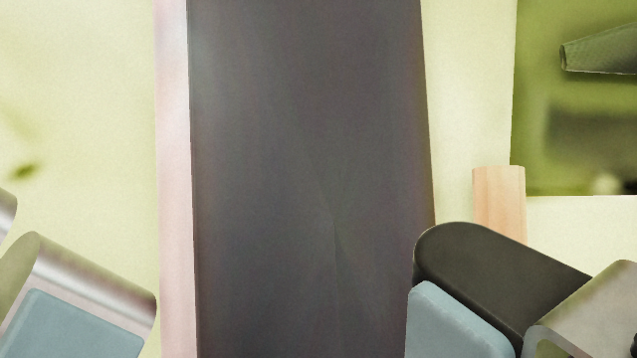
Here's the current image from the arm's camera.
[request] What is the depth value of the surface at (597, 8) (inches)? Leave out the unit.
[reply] 7.7
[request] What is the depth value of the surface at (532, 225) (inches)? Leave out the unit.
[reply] 7.4
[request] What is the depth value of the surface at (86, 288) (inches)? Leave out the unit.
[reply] 4.8
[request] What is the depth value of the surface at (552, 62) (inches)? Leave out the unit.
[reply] 7.7
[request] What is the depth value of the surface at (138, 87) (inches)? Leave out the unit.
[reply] 7.4
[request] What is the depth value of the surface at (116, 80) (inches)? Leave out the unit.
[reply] 7.4
